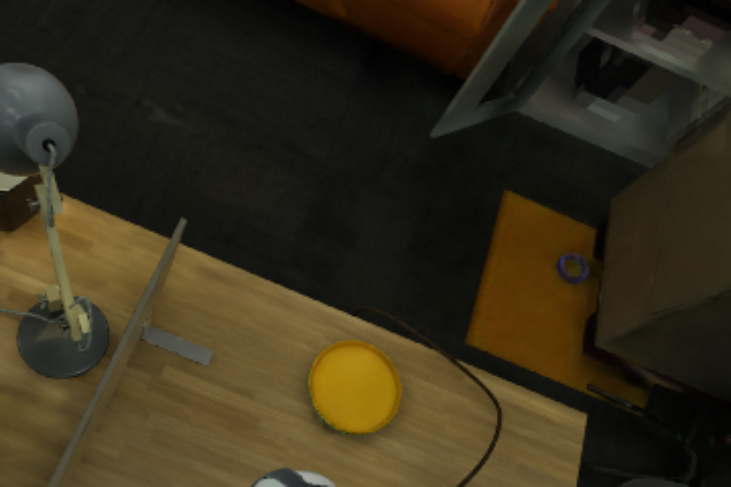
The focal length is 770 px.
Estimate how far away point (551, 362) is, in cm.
241.4
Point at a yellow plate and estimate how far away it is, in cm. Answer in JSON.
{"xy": [350, 400], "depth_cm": 139.8}
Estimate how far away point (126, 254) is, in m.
1.415
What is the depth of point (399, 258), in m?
2.421
